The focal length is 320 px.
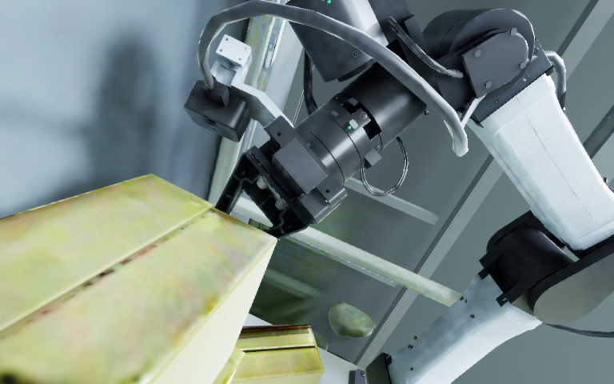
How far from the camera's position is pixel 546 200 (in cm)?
27.9

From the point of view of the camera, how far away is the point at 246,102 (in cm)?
24.0

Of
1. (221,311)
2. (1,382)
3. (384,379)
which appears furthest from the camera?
(384,379)

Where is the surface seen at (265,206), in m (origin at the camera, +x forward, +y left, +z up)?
(0.231, 0.030, -0.011)

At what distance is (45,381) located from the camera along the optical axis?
0.094 m

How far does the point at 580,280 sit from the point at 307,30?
32.3cm

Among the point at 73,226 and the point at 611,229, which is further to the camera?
the point at 611,229

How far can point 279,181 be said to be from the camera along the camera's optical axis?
21.6cm

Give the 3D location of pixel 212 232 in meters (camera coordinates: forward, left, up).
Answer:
(0.189, 0.056, -0.024)

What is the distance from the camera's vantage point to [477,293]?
367 mm

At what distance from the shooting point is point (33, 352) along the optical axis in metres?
0.099

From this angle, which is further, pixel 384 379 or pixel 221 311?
pixel 384 379

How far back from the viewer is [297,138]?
193 millimetres

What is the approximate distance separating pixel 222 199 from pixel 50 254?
0.350ft

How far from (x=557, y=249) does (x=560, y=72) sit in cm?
19.0

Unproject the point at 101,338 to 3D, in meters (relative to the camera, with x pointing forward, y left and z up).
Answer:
(0.111, 0.071, -0.051)

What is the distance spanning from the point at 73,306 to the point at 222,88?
0.148 meters

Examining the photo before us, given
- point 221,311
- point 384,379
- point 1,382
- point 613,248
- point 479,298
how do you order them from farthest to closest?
point 384,379, point 479,298, point 613,248, point 221,311, point 1,382

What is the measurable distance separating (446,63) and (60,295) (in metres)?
0.235

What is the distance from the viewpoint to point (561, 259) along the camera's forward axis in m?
0.314

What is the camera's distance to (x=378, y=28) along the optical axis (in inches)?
8.43

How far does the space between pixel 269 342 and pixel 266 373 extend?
0.152 feet

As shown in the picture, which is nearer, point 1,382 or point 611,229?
point 1,382
